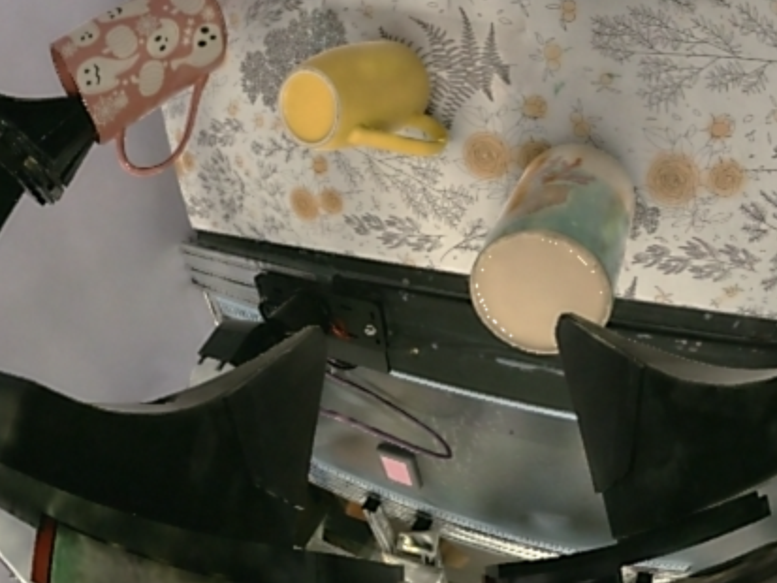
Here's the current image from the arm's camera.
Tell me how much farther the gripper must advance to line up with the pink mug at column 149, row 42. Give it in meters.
about 0.164 m
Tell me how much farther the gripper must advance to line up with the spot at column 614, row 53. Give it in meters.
about 0.189 m
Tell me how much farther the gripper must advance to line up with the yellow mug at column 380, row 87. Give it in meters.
about 0.184 m
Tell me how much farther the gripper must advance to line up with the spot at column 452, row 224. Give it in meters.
about 0.194 m
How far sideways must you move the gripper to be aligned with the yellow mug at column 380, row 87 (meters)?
left by 0.032 m
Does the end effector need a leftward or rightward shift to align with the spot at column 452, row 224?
right
